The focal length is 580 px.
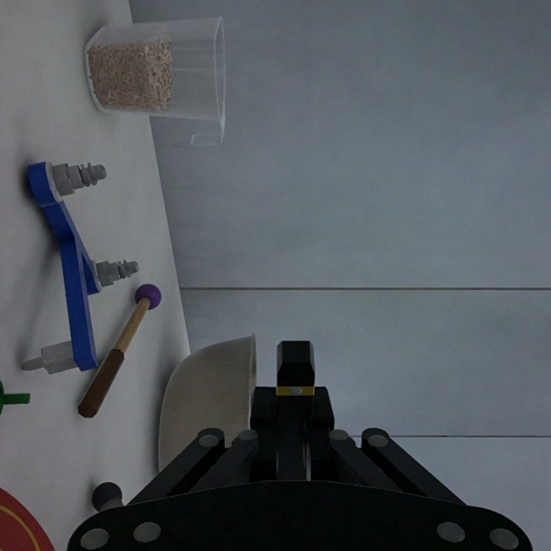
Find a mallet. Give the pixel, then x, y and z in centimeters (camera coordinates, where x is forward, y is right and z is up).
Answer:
(114, 358), at (38.0, -10.7, -5.5)

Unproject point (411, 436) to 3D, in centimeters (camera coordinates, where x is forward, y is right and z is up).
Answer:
(101.0, 23.8, -28.2)

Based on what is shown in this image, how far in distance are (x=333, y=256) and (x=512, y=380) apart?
0.396 metres

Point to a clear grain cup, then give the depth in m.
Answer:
[136, 53], 0.345 m

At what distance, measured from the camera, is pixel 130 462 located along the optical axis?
0.465 m

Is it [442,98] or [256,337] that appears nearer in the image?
[442,98]

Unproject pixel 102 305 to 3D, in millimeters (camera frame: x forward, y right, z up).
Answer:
(388, -117, -20)

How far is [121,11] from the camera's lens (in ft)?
1.419

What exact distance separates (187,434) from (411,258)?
0.318 metres

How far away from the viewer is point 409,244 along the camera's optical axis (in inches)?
25.42

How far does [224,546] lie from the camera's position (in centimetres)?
11.0

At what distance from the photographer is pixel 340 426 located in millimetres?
981

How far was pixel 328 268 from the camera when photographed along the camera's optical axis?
2.209ft

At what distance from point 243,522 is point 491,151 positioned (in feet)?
1.712

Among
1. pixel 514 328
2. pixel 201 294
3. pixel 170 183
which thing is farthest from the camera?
pixel 514 328

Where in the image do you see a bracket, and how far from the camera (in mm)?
(83,352), 259 mm

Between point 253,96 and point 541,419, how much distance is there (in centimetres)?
75.3

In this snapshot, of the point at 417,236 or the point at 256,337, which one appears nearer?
the point at 417,236

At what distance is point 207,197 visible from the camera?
599mm

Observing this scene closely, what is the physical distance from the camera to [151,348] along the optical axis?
54.5 cm
